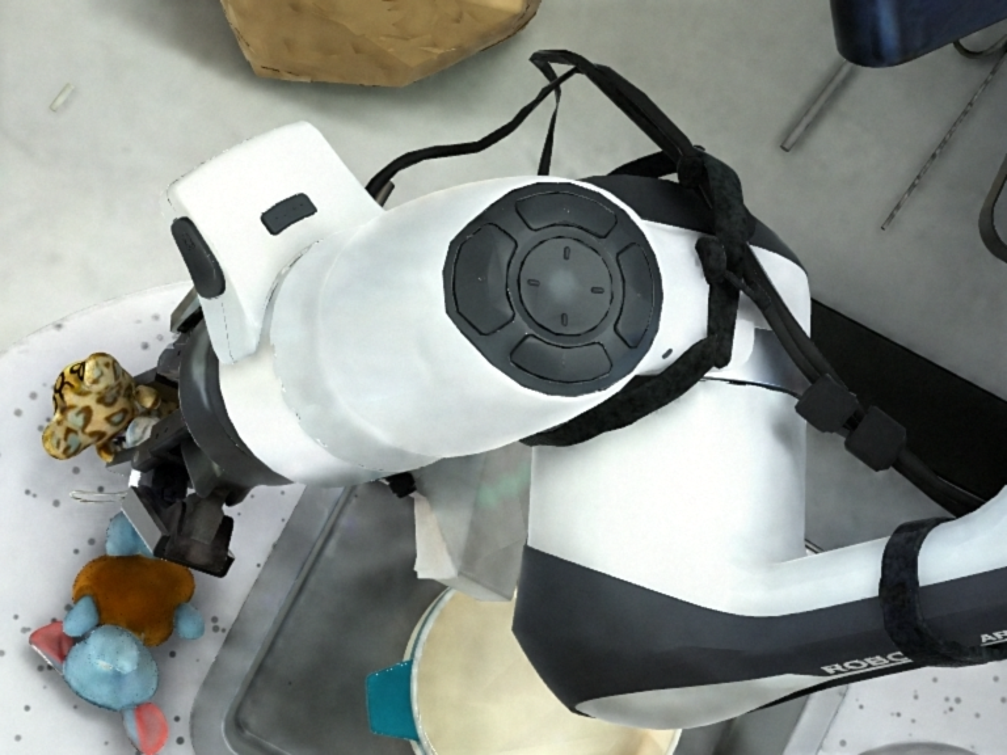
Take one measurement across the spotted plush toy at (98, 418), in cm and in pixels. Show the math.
Real size ≈ 4.2 cm
Endpoints: (69, 458), (130, 376)
Apparent size = √((130 - 69)² + (458 - 376)²) = 102 px
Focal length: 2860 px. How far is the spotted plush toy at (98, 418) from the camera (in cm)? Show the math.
Depth = focal length · real size / apparent size = 2860 · 4.2 / 102 = 117.8 cm
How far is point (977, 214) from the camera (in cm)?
191.1
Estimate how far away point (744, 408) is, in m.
0.95
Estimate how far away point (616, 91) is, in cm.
99.2
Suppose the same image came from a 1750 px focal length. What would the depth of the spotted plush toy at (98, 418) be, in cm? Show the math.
Depth = focal length · real size / apparent size = 1750 · 4.2 / 102 = 72.1 cm
